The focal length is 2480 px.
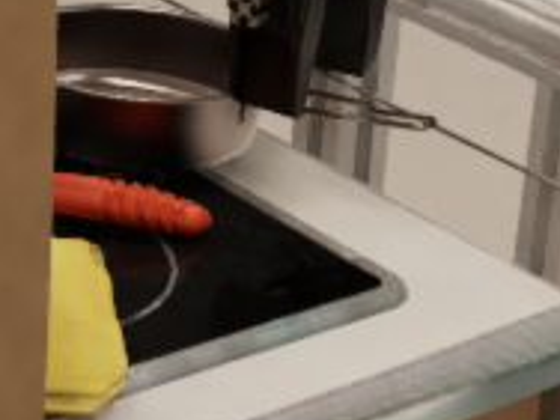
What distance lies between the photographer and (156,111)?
2.687 ft

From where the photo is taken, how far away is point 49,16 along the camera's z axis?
0.62 m

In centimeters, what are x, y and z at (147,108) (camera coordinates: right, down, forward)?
(-4.4, -3.3, 81.8)

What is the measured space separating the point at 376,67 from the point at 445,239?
559 millimetres

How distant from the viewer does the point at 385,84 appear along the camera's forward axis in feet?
4.53

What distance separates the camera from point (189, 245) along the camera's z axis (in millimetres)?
792

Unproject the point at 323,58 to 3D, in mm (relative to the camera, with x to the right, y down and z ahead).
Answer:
(15, -52, 852)

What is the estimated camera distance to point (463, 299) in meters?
0.78

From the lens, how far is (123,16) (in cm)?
90.1

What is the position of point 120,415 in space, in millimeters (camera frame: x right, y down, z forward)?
(-45, 58, 698)

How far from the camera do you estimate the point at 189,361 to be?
2.369 ft

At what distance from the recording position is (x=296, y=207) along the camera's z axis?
835 mm

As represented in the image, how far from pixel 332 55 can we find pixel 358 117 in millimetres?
37

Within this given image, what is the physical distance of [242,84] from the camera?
812mm

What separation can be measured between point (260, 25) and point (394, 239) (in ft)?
0.29
